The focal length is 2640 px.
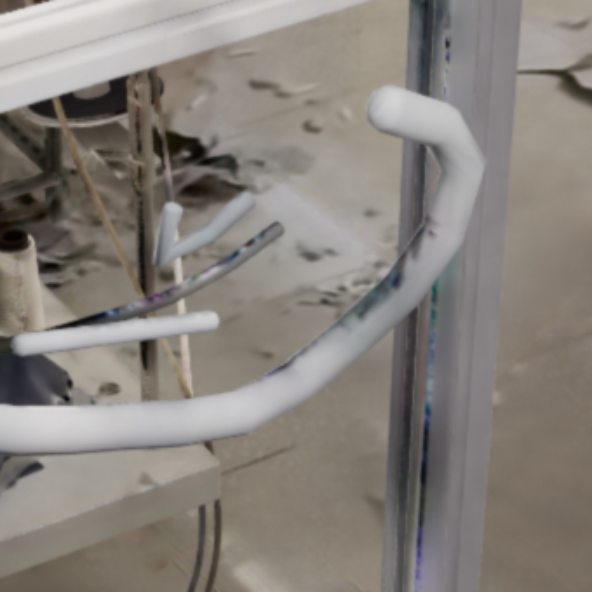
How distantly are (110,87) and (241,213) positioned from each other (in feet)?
3.330

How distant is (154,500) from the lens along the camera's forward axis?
228.5 centimetres

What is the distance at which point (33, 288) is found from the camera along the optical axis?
2.429 meters

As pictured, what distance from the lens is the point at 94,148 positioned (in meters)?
2.228

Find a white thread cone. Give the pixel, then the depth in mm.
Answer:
(11, 296), 2422 mm

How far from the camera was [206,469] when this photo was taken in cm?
230.1

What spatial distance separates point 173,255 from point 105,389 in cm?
116.0

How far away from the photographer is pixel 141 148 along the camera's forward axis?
2.180 meters

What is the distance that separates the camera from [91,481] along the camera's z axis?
2.282 meters

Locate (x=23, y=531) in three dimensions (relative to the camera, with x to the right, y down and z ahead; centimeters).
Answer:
(-22.9, 19.9, 222.2)

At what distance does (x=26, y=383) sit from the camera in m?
2.333

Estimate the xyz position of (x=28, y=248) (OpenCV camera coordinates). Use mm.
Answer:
(-244, -44, 2407)

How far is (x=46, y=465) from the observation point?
7.549 ft
